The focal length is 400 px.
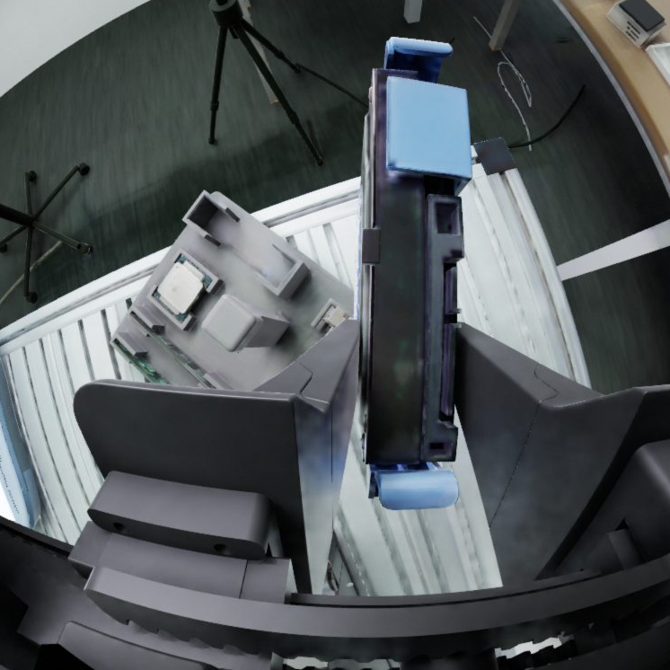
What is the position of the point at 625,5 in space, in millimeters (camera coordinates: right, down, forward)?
(512, -571, 380)

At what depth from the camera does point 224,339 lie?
24.7cm

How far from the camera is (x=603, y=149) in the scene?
1.144m

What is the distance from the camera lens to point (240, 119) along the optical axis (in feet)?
4.137

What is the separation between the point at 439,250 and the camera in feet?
0.287

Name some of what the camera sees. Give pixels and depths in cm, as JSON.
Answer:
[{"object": "green ram stick", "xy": [152, 332], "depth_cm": 37.4}, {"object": "silver cpu", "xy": [190, 285], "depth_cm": 37.8}, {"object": "hard drive", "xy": [418, 369], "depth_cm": 8.8}, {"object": "tripod", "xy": [231, 11], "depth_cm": 65.9}]

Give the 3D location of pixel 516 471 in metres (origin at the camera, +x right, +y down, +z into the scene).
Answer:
(0.035, 0.027, 0.068)

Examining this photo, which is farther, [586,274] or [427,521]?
[586,274]

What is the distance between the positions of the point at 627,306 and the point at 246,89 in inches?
63.68

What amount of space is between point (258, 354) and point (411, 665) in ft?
1.193

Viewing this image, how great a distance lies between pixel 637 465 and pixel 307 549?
0.047 metres

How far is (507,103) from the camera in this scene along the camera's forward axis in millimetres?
1178

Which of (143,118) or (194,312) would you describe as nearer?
(194,312)

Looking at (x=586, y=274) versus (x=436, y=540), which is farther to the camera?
(x=586, y=274)

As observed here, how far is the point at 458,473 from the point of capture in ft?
1.234

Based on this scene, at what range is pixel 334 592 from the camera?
31.6 cm

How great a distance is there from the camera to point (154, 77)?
1.300m

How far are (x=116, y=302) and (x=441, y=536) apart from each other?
446 mm
